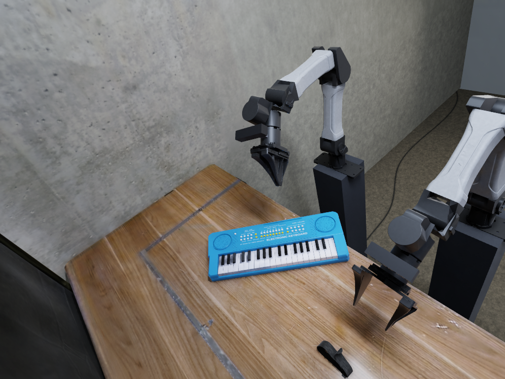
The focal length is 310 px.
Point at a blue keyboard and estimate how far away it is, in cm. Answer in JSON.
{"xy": [305, 232], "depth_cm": 96.2}
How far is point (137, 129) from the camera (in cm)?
119.6
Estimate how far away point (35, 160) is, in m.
1.026
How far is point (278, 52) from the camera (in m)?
1.475
